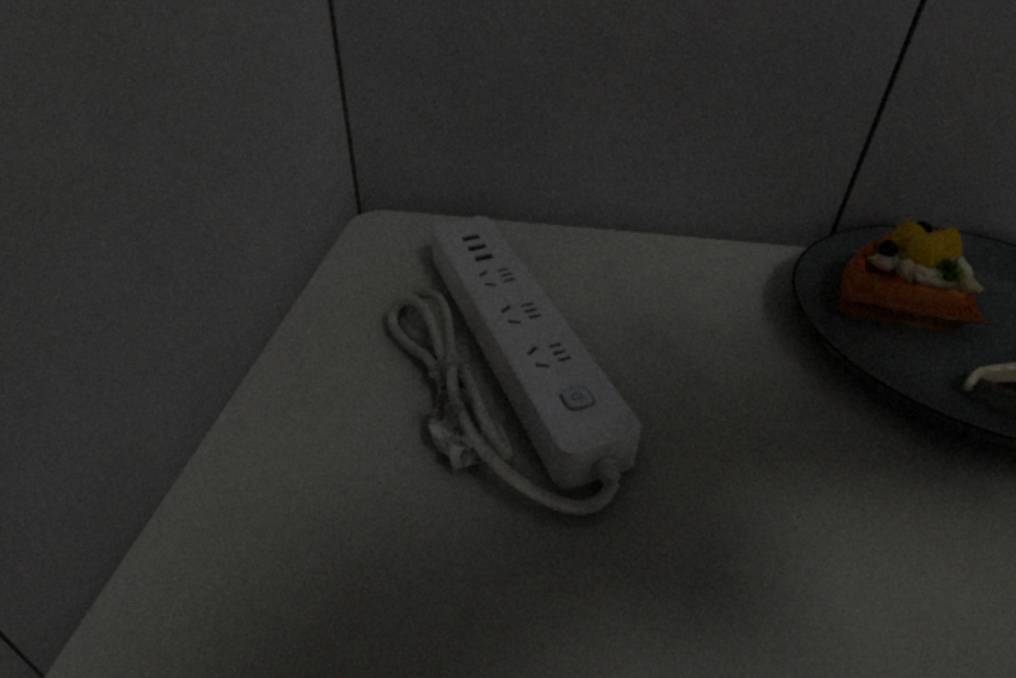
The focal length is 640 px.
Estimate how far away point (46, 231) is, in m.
0.247
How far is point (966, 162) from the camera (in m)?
0.462
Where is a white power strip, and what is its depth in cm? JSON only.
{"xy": [541, 357], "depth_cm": 37.2}
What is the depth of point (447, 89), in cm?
50.2
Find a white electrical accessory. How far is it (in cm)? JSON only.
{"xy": [467, 411], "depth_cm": 35.6}
